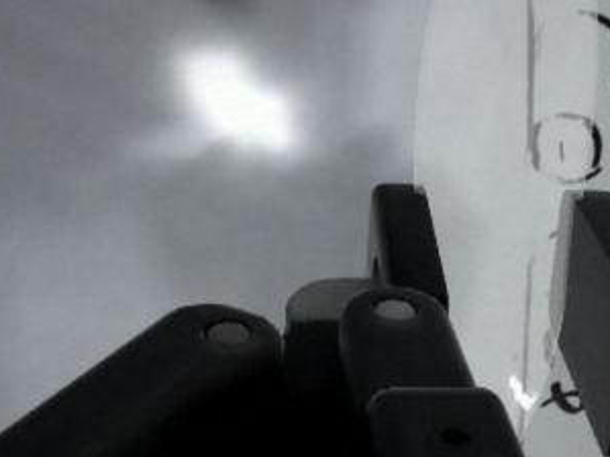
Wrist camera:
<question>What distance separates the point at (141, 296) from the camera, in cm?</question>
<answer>25cm</answer>
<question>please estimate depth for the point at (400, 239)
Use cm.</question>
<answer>15cm</answer>
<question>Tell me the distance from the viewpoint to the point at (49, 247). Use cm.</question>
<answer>24cm</answer>
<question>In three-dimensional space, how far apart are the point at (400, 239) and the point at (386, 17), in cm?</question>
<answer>10cm</answer>
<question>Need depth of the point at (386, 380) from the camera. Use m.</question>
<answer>0.11m</answer>
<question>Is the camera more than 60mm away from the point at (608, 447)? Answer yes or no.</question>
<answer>yes</answer>
